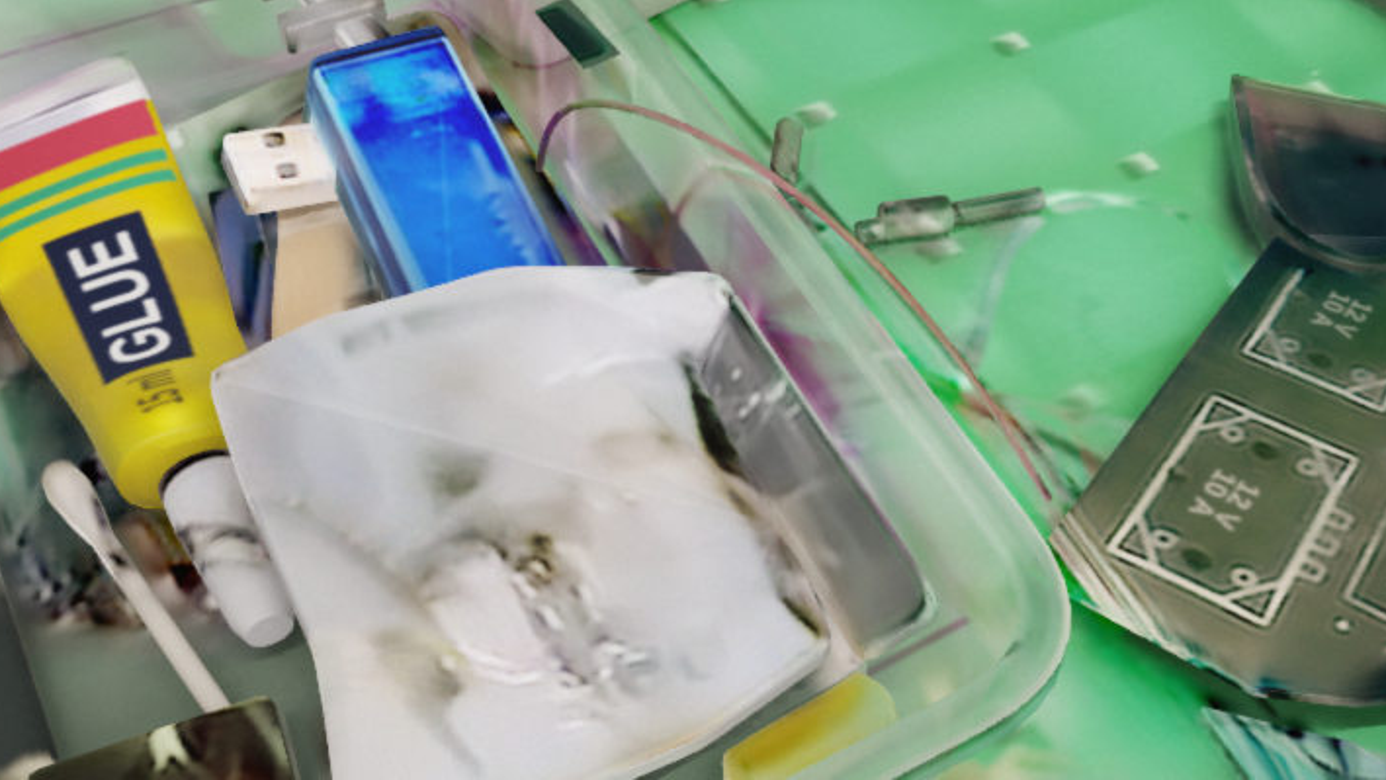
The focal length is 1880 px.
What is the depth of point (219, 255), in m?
0.267
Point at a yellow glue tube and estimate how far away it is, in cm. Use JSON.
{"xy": [133, 300], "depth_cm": 24.3}
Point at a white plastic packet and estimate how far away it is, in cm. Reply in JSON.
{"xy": [399, 452], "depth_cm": 21.3}
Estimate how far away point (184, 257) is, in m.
0.253
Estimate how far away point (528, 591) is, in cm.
20.8
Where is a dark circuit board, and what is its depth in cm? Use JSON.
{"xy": [1326, 434], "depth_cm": 25.7}
